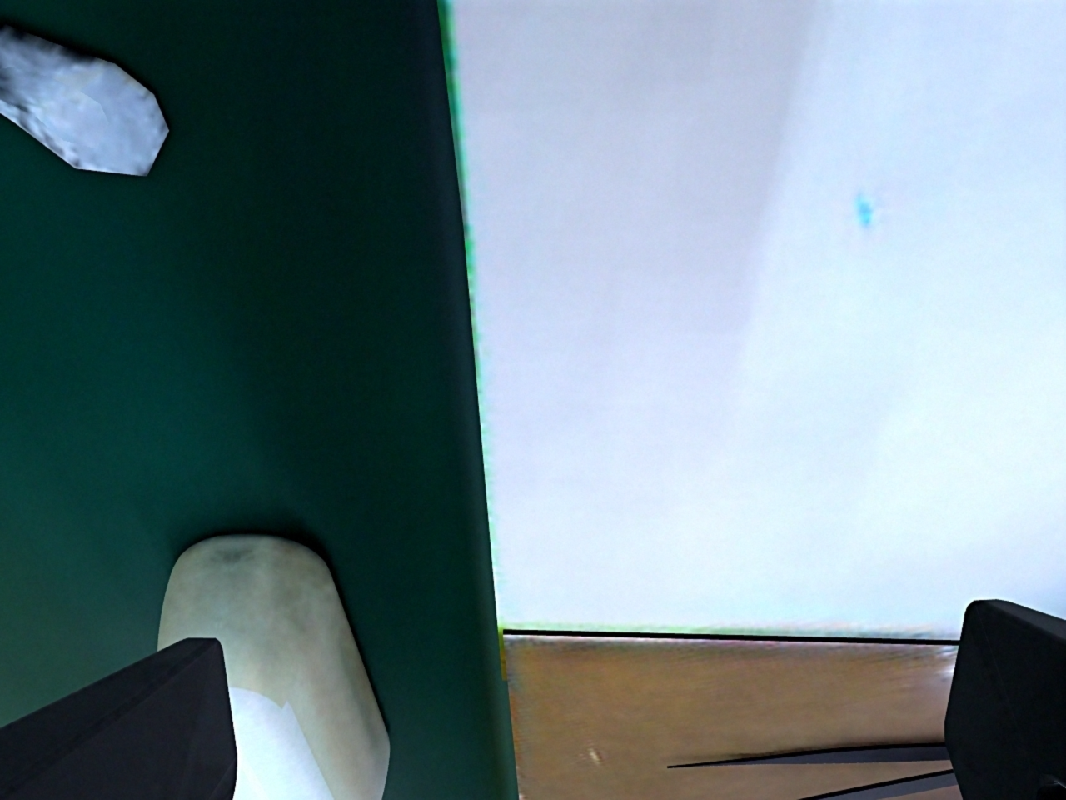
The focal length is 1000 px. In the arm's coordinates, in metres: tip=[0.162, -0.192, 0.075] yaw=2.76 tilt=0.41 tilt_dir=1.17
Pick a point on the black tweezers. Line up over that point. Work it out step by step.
Black tweezers: at (911, 751)
Going straight down, the gripper lands at: (571, 129)
Error right in the picture ≈ 0.098 m
Error up in the picture ≈ -0.189 m
Picture right, in the arm's axes = (cos(yaw), sin(yaw)) = (cos(2.76), sin(2.76)) = (-0.928, 0.372)
Picture up, in the arm's axes = (-sin(yaw), cos(yaw)) = (-0.372, -0.928)
Move = error right · picture right + error up · picture up = 0.098 · (-0.928, 0.372) + (-0.189) · (-0.372, -0.928) = (-0.021, 0.212) m
New position = tip + move = (0.162, -0.192) + (-0.021, 0.212) = (0.141, 0.020) m
Distance to move = √((-0.021)² + 0.212²) = 0.213 m
Lined up to begin with (within 0.02 m)? 0.213 ≥ 0.02, so no
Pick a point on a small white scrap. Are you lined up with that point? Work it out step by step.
Small white scrap: at (54, 79)
Going straight down, the gripper lands at: (571, 129)
Error right in the picture ≈ -0.072 m
Error up in the picture ≈ 0.009 m
Picture right, in the arm's axes = (cos(yaw), sin(yaw)) = (cos(2.76), sin(2.76)) = (-0.928, 0.372)
Picture up, in the arm's axes = (-sin(yaw), cos(yaw)) = (-0.372, -0.928)
Move = error right · picture right + error up · picture up = -0.072 · (-0.928, 0.372) + 0.009 · (-0.372, -0.928) = (0.063, -0.035) m
New position = tip + move = (0.162, -0.192) + (0.063, -0.035) = (0.225, -0.227) m
Distance to move = √(0.063² + (-0.035)²) = 0.072 m
Lined up (within 0.02 m)? 0.072 ≥ 0.02, so no
